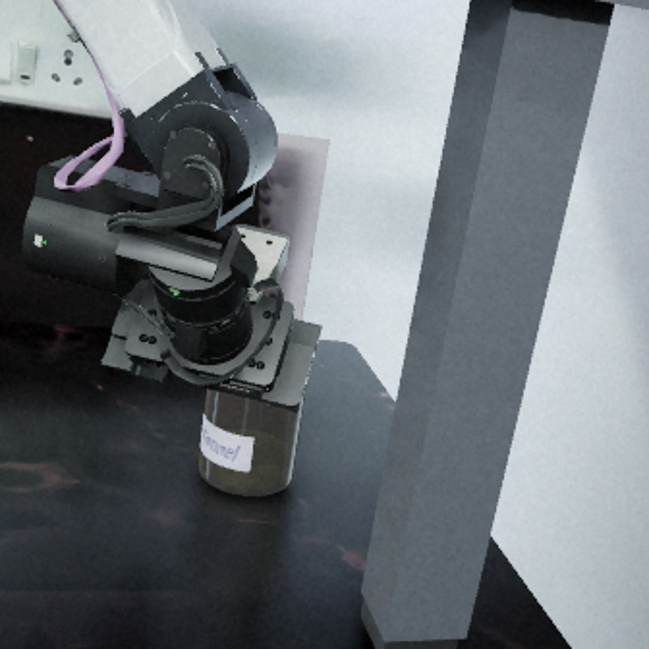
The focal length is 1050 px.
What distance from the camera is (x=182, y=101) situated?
58.5 centimetres

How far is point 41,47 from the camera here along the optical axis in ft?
3.834

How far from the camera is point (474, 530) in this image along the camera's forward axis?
2.065ft

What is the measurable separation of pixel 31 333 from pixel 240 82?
0.550m

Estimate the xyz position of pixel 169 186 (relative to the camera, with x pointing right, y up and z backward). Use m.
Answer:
(-0.084, 0.075, -0.585)

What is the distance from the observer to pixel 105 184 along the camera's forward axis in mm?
623

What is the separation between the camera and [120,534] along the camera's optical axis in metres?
0.755

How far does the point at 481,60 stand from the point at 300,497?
41.5cm

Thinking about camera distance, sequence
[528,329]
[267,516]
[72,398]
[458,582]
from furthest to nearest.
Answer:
[72,398] → [267,516] → [458,582] → [528,329]

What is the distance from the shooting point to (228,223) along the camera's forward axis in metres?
0.633

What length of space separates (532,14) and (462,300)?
0.150m

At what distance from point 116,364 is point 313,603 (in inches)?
8.39

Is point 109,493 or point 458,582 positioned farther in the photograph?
point 109,493

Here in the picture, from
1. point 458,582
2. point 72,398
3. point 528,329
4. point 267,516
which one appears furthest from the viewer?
point 72,398

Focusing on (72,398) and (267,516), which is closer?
(267,516)

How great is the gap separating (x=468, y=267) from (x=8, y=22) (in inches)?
30.31

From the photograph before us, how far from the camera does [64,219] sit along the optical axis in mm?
628

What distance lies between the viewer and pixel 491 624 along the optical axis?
70.9 centimetres

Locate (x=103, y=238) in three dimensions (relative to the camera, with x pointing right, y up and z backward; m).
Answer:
(-0.128, 0.049, -0.624)

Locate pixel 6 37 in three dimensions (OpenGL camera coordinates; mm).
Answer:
(-335, 302, -1157)

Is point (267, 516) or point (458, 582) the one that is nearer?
point (458, 582)

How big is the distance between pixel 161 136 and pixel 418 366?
194mm

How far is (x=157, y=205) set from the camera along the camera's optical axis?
0.596 m
